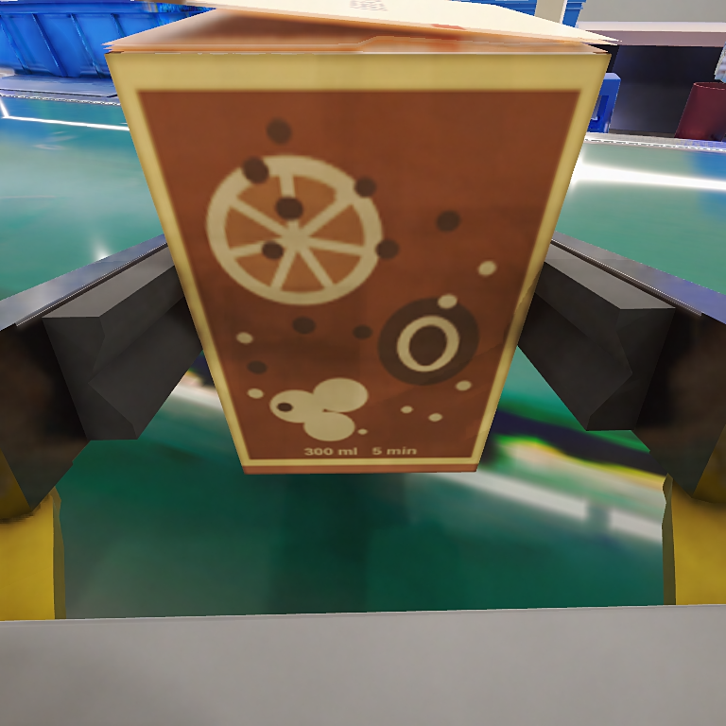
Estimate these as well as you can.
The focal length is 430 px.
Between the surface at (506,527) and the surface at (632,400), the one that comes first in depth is the surface at (632,400).
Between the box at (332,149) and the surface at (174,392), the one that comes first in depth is the box at (332,149).
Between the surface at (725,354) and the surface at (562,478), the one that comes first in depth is the surface at (725,354).
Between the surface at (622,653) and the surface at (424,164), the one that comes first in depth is the surface at (622,653).
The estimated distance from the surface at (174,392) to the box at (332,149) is 6.5 inches.
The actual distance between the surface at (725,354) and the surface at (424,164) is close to 1.9 inches.
